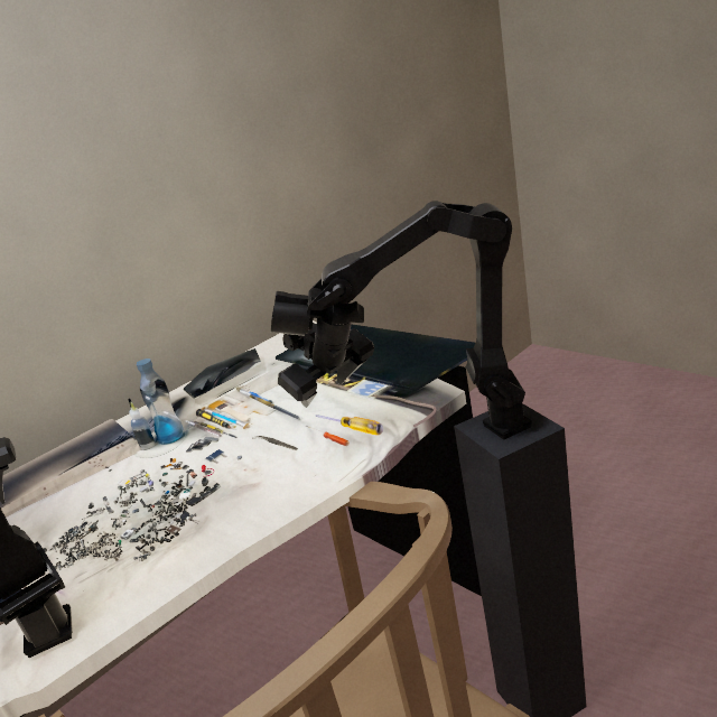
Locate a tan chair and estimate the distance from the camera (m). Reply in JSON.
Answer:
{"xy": [390, 673], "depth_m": 1.122}

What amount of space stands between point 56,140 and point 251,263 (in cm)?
60.8

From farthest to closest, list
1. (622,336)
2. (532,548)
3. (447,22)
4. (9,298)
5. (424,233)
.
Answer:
(622,336)
(447,22)
(9,298)
(532,548)
(424,233)

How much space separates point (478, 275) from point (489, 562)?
59.8cm

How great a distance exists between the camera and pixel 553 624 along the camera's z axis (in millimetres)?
1314

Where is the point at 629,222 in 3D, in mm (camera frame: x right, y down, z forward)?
(1033, -520, 2507)

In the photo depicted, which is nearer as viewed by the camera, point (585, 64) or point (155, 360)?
point (155, 360)

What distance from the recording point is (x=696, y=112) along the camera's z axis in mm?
2181

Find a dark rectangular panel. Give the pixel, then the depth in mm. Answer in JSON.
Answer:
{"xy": [62, 467], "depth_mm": 1347}

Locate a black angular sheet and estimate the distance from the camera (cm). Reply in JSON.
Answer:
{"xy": [196, 388], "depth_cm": 151.9}

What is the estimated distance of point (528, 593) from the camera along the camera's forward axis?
125.0cm

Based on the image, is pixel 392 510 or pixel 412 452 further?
pixel 412 452

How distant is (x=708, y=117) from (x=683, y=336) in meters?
0.818

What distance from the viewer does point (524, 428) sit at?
116.7 centimetres

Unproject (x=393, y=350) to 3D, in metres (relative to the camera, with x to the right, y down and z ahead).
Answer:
(0.084, -0.020, 1.556)

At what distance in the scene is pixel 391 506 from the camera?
106.3cm

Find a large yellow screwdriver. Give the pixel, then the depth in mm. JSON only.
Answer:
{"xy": [365, 426], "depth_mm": 1250}

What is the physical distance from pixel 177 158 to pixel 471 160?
1258mm

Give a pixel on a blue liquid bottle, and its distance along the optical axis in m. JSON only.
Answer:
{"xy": [148, 390], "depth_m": 1.331}

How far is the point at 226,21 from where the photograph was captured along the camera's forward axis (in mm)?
1733

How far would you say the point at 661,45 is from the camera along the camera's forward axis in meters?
2.167

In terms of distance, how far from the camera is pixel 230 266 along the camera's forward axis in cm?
187.2
